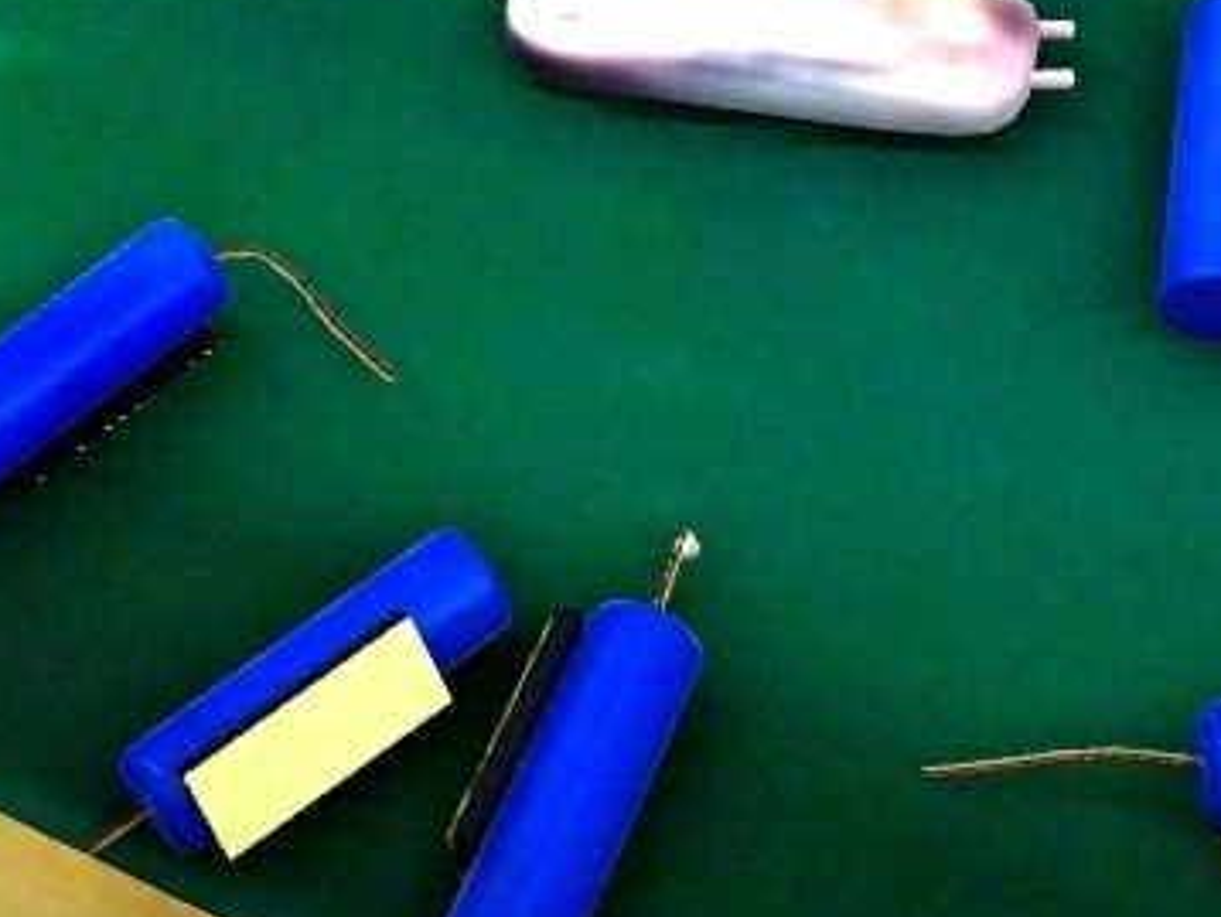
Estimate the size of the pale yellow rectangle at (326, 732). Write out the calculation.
Physical span ≈ 4.4 cm
Edge pixels: (208, 817), (431, 658)
Span in pixels = √((431 − 208)² + (817 − 658)²) = 274 px
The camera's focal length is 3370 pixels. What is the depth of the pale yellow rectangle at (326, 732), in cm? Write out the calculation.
Depth = focal length × physical span ÷ span in pixels = 3370 × 4.4 ÷ 274 = 54.1 cm
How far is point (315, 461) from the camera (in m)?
0.58
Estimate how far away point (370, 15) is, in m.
0.64
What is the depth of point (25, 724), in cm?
56.1
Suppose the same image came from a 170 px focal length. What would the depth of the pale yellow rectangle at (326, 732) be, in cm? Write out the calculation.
Depth = focal length × physical span ÷ span in pixels = 170 × 4.4 ÷ 274 = 2.7 cm
